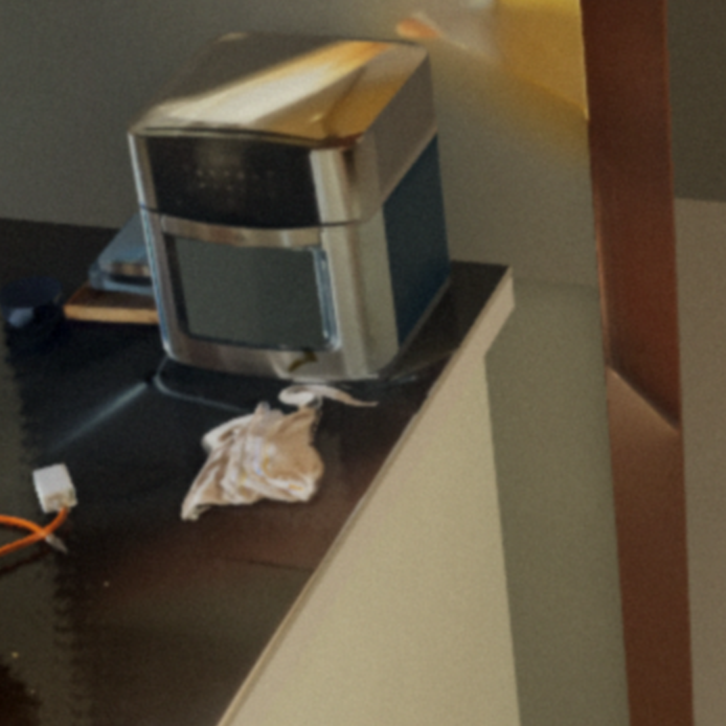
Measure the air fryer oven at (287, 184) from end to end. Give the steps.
Physical size ≈ 48.5 cm
Edges: (271, 31), (308, 384)
Size in the image = √((308 − 271)² + (384 − 31)²) = 355 px
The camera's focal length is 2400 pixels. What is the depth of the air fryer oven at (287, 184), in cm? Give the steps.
Depth = focal length × physical size ÷ size in the image = 2400 × 48.5 ÷ 355 = 327.9 cm
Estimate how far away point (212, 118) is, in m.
3.080
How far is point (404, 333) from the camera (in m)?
3.224
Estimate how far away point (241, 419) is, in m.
3.103
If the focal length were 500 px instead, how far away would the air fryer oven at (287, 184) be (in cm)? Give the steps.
Depth = focal length × physical size ÷ size in the image = 500 × 48.5 ÷ 355 = 68.3 cm
